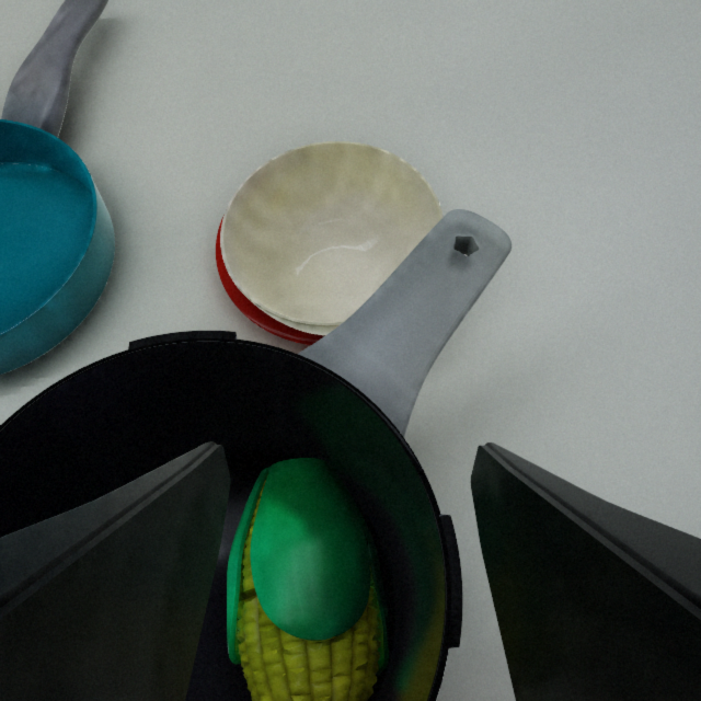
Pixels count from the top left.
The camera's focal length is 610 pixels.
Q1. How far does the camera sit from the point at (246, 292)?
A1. 207 mm.

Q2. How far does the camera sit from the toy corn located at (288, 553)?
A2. 165 mm.

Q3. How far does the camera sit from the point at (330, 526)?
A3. 172 mm.

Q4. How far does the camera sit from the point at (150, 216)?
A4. 272 mm.

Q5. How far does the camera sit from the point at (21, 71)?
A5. 276 mm.

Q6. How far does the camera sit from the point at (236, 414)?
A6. 193 mm.

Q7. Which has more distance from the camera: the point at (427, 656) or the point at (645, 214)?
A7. The point at (645, 214).

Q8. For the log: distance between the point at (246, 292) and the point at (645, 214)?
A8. 184 mm.

